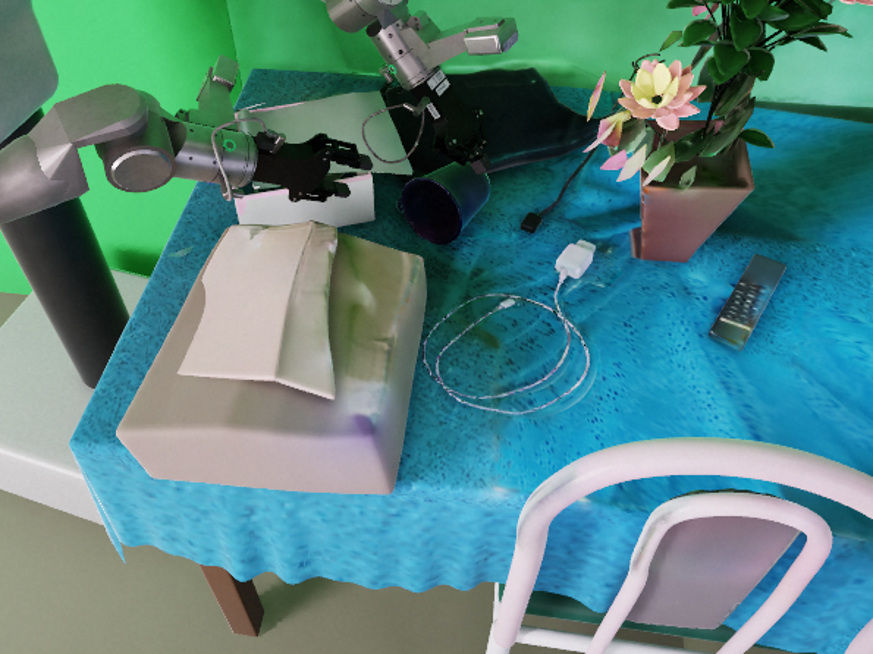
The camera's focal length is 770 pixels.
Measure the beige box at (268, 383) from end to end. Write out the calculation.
Physical span ≈ 31.1 cm
Endpoints: (251, 486), (295, 223)
Span in pixels = √((295 − 251)² + (486 − 223)²) = 267 px
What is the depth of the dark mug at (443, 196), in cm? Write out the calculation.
Physical span ≈ 9.1 cm
Endpoints: (419, 177), (470, 219)
Span in pixels = √((470 − 419)² + (219 − 177)²) = 66 px
Depth = focal length × physical span ÷ span in pixels = 770 × 9.1 ÷ 66 = 106.2 cm
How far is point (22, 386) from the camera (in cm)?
150.2
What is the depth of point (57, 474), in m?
1.383
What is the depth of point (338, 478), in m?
0.790
